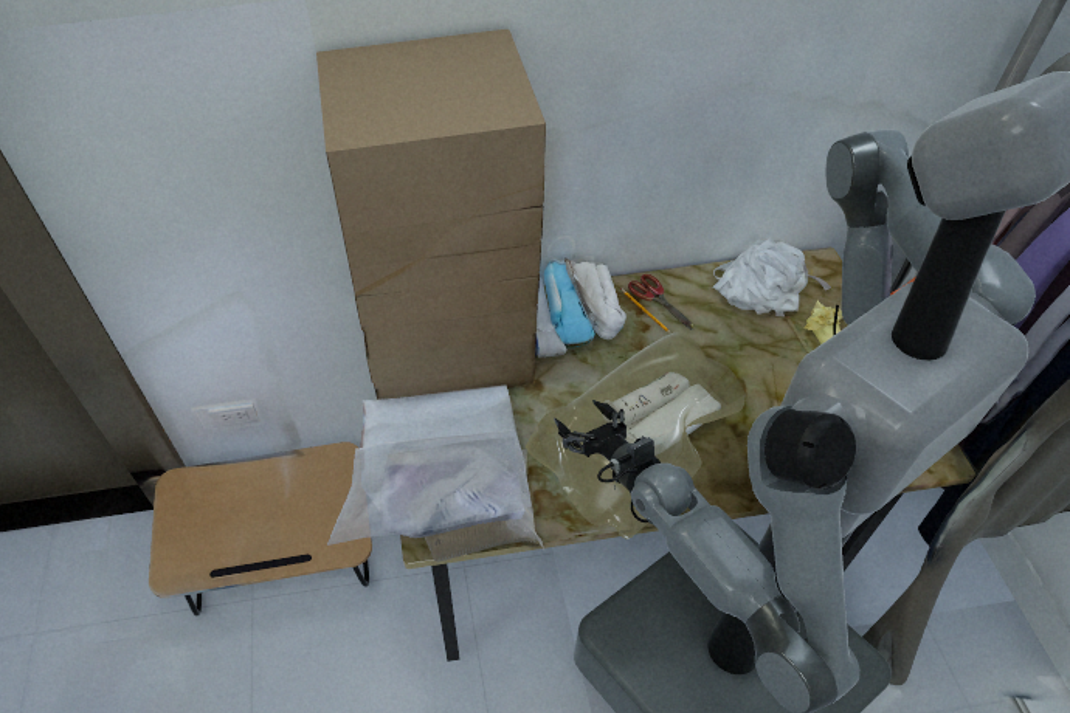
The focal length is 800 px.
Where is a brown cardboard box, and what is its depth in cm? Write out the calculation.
Location: (450, 101)
Endpoints: (322, 123), (534, 97)
Span in the image = √((534 − 322)² + (123 − 97)²) = 214 px
Real span ≈ 36.2 cm
Distance = focal length × real span / span in the image = 800 × 36.2 / 214 = 135.3 cm
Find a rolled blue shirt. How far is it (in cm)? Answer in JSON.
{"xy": [559, 292], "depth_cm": 194.0}
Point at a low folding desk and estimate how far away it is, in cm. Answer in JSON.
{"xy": [230, 523], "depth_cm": 223.3}
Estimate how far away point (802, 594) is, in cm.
110.4
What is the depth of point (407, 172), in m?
1.35
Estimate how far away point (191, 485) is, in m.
2.31
